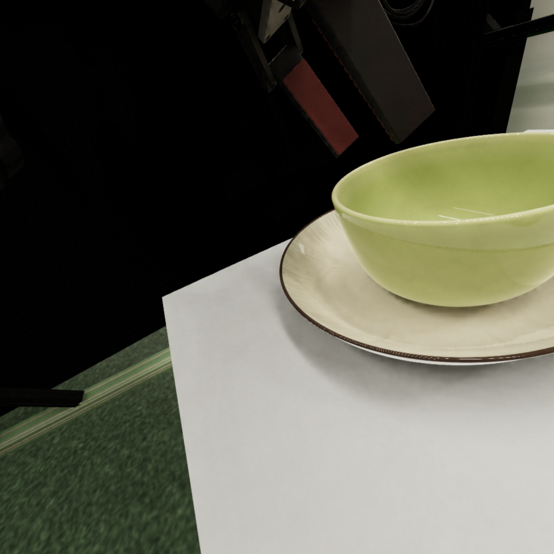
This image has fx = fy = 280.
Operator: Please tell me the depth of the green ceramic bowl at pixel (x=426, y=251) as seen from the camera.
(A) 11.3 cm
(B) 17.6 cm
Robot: (A)
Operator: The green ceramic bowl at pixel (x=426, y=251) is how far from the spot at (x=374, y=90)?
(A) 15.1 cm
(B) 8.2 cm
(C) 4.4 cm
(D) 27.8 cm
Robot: (B)
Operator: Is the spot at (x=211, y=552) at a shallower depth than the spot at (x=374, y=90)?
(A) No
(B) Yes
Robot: (B)
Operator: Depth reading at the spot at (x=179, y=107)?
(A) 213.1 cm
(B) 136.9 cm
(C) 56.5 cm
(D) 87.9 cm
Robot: (D)
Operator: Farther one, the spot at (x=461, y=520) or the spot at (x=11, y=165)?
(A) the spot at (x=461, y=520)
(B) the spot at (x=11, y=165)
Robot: (B)
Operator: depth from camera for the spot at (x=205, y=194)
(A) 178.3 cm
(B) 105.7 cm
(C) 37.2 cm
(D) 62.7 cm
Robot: (B)
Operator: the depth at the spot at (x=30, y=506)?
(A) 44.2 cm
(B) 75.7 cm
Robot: (B)
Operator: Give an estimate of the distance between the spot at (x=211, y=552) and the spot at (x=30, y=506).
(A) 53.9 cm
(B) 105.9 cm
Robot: (B)
